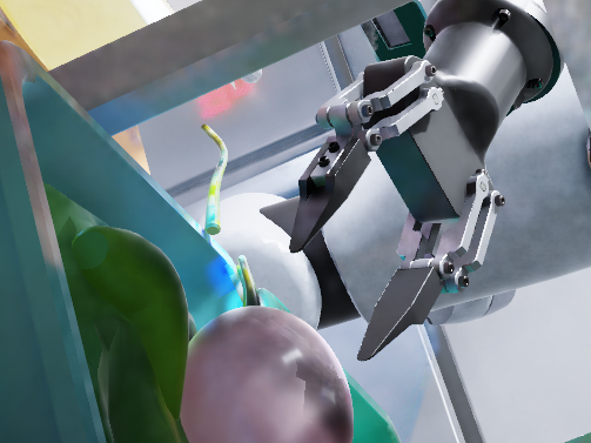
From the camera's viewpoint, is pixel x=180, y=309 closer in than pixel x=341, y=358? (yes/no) yes
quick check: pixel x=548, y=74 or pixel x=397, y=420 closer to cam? pixel x=548, y=74
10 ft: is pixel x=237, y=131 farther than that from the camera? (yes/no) no
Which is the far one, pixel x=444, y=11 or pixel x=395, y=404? pixel x=395, y=404
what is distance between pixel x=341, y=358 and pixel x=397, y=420 about 0.4 ft
